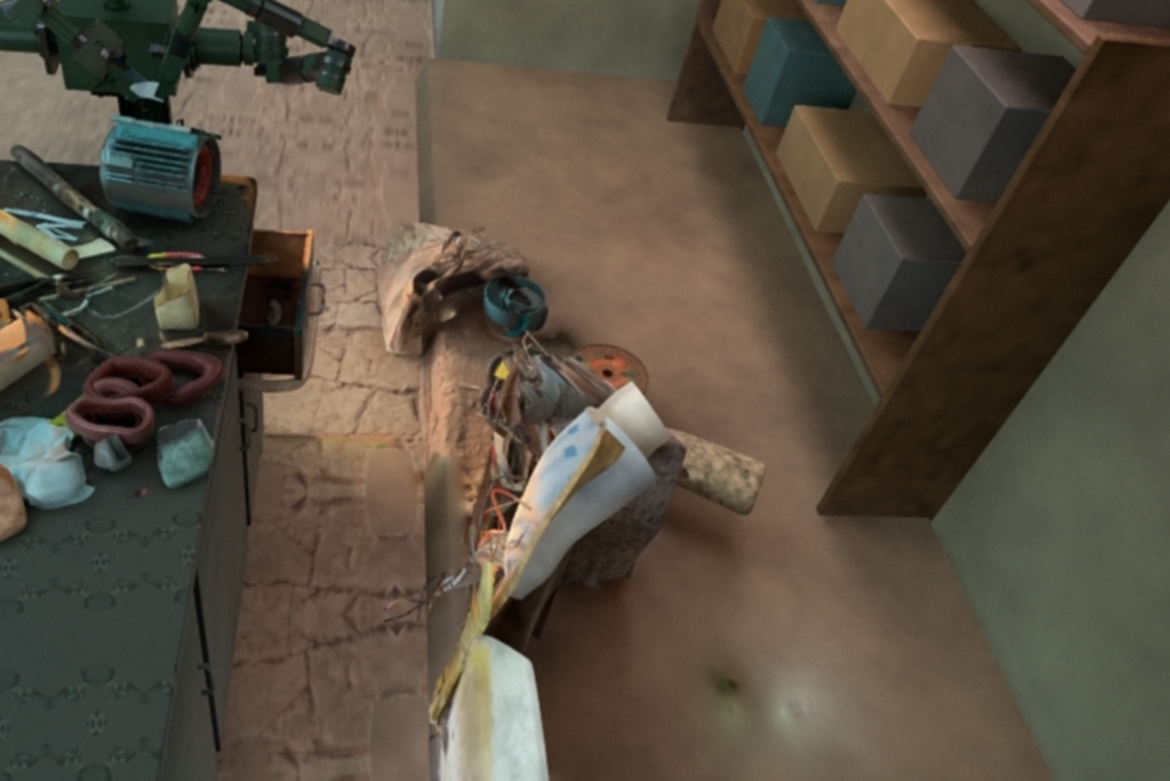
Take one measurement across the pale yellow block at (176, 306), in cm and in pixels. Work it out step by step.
Actual size ≈ 12.7 cm
Edges: (176, 265), (176, 329)
Size in the image = 329 - 265 = 64 px
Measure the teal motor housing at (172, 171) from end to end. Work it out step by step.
Actual size ≈ 26.7 cm
Edges: (101, 160), (219, 179)
Size in the image = √((219 - 101)² + (179 - 160)²) = 120 px
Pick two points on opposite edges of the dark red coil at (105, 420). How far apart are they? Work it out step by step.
Actual size ≈ 14.5 cm
Edges: (64, 420), (153, 420)
Size in the image = 153 - 64 = 89 px
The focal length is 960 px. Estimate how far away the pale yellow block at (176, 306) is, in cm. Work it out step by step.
Distance from the camera = focal length · actual size / size in the image = 960 · 12.7 / 64 = 190.5 cm
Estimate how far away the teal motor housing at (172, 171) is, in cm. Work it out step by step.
Distance from the camera = focal length · actual size / size in the image = 960 · 26.7 / 120 = 213.6 cm
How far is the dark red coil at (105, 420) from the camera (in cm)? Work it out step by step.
Distance from the camera = focal length · actual size / size in the image = 960 · 14.5 / 89 = 156.4 cm
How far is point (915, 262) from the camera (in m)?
2.59
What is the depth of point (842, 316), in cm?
279.2
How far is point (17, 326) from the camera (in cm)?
173.8
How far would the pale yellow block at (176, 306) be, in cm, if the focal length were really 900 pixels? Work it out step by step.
Distance from the camera = focal length · actual size / size in the image = 900 · 12.7 / 64 = 178.6 cm
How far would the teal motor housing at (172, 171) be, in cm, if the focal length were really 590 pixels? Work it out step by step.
Distance from the camera = focal length · actual size / size in the image = 590 · 26.7 / 120 = 131.3 cm
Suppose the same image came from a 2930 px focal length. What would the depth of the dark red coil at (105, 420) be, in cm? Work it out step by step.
Distance from the camera = focal length · actual size / size in the image = 2930 · 14.5 / 89 = 477.4 cm
